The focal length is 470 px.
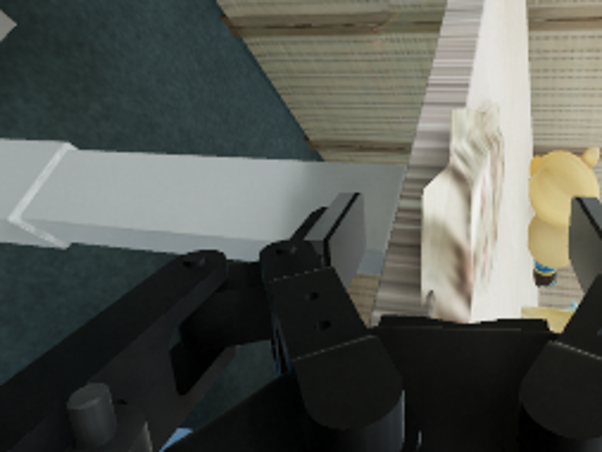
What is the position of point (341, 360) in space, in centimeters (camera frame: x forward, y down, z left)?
(6.8, 1.8, -0.7)

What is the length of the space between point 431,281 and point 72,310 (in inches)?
35.74

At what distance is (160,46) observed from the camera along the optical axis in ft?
3.45

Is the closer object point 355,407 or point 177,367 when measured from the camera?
point 355,407

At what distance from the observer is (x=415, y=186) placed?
219 mm

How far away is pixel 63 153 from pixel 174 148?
63.8cm

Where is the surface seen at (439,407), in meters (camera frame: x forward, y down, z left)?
(0.068, 0.025, -0.020)

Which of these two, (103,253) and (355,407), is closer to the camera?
(355,407)

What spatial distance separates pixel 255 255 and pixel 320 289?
31.2 cm

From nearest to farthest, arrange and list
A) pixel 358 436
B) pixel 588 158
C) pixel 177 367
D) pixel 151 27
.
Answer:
pixel 358 436
pixel 177 367
pixel 588 158
pixel 151 27

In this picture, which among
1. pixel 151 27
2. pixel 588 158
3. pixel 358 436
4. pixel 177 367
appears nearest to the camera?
pixel 358 436

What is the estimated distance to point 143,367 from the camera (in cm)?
9.8

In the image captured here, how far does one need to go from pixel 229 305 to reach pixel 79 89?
92.0 cm

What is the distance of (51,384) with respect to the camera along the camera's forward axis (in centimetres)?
8.9

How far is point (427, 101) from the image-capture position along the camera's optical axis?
238 millimetres

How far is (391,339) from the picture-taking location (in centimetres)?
8.4

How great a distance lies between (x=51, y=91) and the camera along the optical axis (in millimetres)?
896

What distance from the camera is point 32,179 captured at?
1.609 feet

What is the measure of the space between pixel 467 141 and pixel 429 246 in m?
0.05

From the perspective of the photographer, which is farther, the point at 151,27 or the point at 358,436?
the point at 151,27

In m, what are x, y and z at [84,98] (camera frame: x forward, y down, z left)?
(0.943, -0.230, 0.343)

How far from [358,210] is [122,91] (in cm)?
94.7

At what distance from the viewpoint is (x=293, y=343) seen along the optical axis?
7.8cm
